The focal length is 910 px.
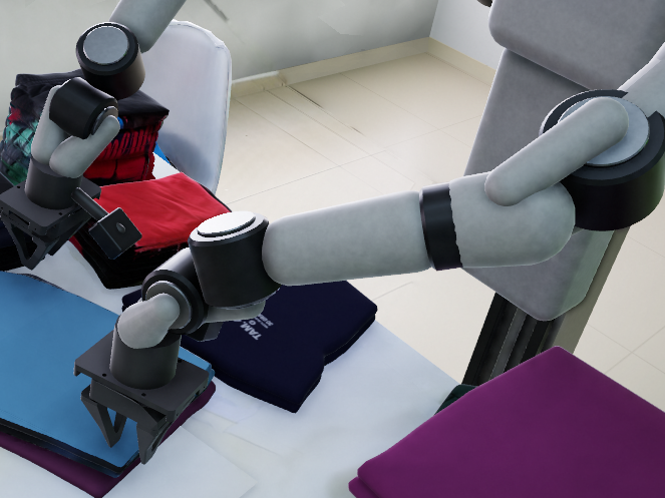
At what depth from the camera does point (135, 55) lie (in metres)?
0.924

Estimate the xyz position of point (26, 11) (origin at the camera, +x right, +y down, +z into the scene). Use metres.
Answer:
(-0.912, -0.709, 2.686)

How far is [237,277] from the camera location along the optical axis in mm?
675

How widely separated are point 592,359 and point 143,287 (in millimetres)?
2065

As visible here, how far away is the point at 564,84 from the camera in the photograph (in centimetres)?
92.4

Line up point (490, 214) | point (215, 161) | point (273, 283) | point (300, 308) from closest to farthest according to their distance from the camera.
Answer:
point (490, 214), point (273, 283), point (300, 308), point (215, 161)

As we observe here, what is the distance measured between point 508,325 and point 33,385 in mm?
629

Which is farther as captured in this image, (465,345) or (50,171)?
(465,345)

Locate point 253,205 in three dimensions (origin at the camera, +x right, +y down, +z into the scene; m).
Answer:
(-0.252, -0.137, 2.886)

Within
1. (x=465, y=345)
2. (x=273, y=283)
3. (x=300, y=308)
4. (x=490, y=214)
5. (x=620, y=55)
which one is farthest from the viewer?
(x=465, y=345)

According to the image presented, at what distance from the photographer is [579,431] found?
3.051ft

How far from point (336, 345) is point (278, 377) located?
99 millimetres

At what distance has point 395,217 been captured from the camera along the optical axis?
651mm

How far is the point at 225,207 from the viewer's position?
3.926 ft

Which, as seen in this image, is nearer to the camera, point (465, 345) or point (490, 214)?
point (490, 214)

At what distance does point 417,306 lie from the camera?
261.4 centimetres

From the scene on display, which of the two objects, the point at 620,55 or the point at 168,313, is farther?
the point at 620,55

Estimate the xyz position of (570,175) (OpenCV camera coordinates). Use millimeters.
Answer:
(165, -51, 633)

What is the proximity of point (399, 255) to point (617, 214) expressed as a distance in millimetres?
157

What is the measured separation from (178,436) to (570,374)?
1.414 ft

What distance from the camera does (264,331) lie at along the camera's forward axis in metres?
1.052

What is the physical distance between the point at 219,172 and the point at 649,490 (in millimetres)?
1222

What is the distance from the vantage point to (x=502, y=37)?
3.041 feet
